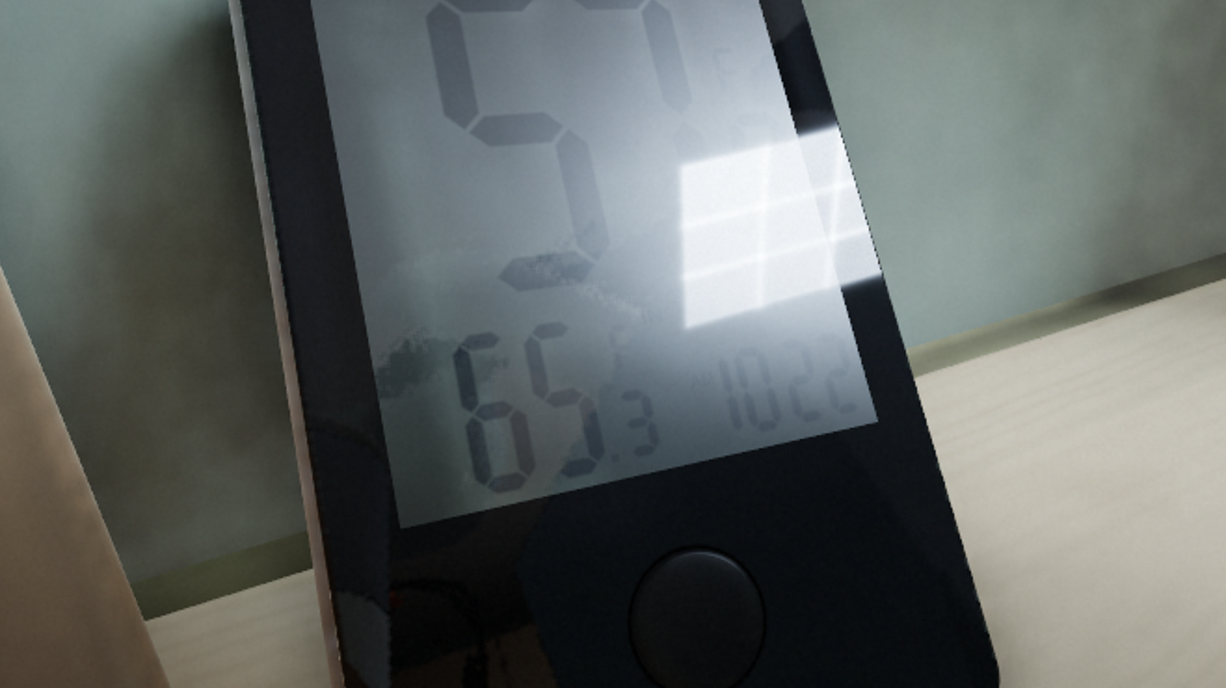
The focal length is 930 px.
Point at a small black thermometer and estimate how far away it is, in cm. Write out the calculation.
Location: (518, 123)
Endpoints: (290, 414), (898, 322)
Apparent span = √((898 - 290)² + (414 - 322)²) = 615 px
True span ≈ 5.8 cm
Depth = focal length · true span / apparent span = 930 · 5.8 / 615 = 8.8 cm
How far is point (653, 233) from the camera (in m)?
0.090
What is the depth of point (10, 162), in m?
0.095
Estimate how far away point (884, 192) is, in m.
0.166
